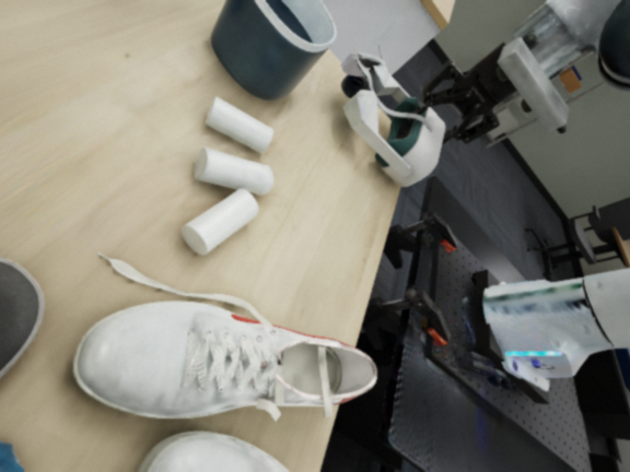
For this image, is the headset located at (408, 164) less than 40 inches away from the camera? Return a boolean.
True

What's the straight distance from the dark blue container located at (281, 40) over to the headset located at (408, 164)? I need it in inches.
~11.2 inches

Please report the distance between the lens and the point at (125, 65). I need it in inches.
~12.3 inches

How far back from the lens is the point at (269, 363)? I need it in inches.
~8.7 inches

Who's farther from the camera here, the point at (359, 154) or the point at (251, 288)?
The point at (359, 154)

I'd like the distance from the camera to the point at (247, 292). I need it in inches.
~12.3 inches

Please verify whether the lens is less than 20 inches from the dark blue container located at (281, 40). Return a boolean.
True

